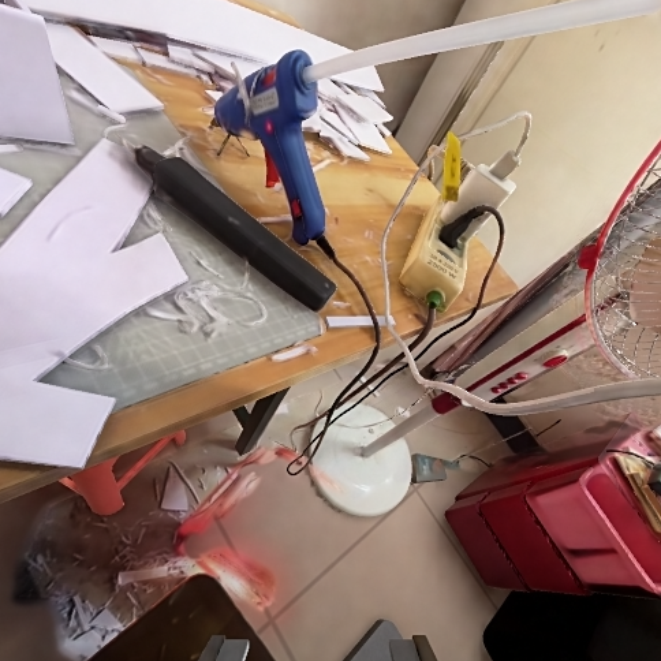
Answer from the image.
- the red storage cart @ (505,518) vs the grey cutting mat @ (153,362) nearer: The grey cutting mat
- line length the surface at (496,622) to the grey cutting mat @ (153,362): 121 centimetres
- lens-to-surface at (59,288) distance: 17 centimetres
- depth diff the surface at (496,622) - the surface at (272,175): 44 centimetres
